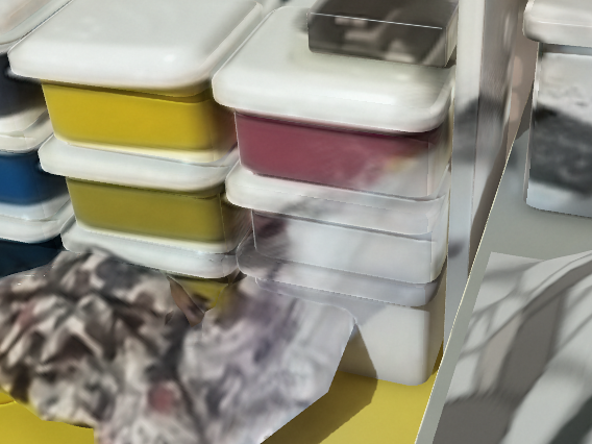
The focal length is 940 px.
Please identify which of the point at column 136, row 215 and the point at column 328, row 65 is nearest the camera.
The point at column 328, row 65 is nearer the lens.

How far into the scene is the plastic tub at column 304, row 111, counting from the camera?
Roughly 460 millimeters from the viewpoint.

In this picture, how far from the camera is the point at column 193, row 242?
Approximately 551 millimeters.

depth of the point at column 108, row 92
About 510 millimeters.

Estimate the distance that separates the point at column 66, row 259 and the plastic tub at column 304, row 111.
~210 millimeters

